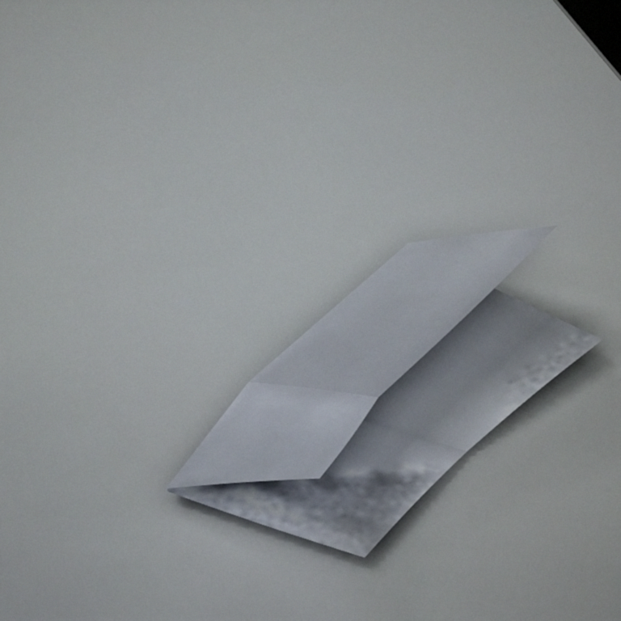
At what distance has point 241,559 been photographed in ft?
1.900

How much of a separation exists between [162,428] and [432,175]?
0.396ft

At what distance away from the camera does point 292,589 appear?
1.874 feet

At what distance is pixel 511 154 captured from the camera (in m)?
0.693

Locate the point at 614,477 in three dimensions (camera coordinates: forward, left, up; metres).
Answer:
(0.594, -0.072, -0.040)

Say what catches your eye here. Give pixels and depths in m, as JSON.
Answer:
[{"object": "folded paper", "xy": [384, 344], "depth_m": 0.606}]

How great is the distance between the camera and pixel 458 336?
0.626 m

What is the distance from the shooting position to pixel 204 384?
62.6cm

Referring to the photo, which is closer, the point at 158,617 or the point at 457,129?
the point at 158,617

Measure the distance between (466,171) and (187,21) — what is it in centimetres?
11.2

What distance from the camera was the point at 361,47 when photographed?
736 mm

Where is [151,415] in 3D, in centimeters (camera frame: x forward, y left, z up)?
(61.8, 3.9, -2.6)

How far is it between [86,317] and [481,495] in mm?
121

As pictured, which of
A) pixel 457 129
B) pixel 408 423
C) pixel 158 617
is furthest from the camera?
pixel 457 129

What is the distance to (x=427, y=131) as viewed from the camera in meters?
0.703

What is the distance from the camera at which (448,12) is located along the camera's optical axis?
2.453ft

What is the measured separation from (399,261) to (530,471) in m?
0.074
